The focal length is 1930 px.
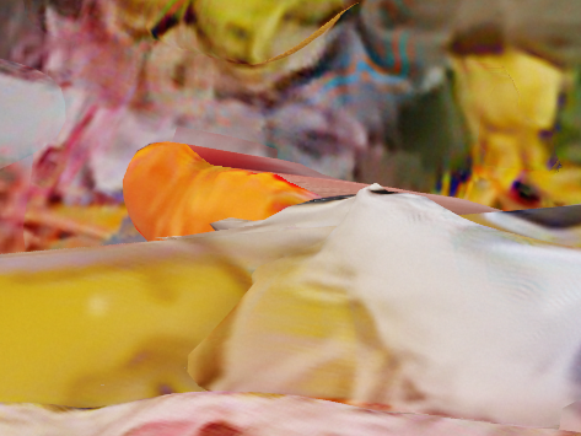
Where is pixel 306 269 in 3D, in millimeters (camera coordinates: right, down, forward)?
(5, 16, 609)

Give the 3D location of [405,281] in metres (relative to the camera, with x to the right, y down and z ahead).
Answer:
(0.035, 0.019, 0.589)

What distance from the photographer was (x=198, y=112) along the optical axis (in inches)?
48.83

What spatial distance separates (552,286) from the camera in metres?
0.586

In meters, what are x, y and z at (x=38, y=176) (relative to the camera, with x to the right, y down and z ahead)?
(-0.163, -0.027, 1.240)

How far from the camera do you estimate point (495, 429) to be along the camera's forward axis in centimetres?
54.2

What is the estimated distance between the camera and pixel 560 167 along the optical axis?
1.142 meters

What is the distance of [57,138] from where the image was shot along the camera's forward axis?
1248 millimetres

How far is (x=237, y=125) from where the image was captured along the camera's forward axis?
4.055ft

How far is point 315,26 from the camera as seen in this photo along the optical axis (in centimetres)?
117.9

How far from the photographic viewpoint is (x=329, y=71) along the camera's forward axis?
1198 mm

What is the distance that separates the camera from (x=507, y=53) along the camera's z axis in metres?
1.120

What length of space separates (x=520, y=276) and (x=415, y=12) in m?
0.575
